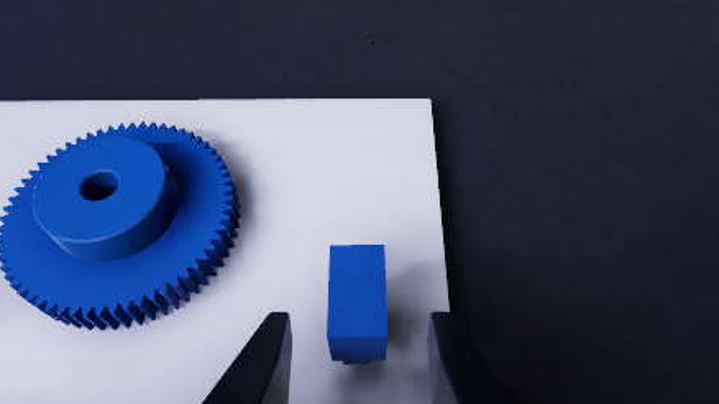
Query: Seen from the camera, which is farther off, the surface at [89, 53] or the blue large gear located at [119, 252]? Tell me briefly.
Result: Looks like the surface at [89, 53].
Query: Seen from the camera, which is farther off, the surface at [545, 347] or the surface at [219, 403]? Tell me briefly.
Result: Looks like the surface at [545, 347].
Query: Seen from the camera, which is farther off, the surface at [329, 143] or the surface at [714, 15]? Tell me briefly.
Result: Looks like the surface at [714, 15].
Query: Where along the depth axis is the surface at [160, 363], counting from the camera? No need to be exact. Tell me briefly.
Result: Maybe 5 inches.
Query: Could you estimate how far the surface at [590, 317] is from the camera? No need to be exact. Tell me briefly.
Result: 5 inches.
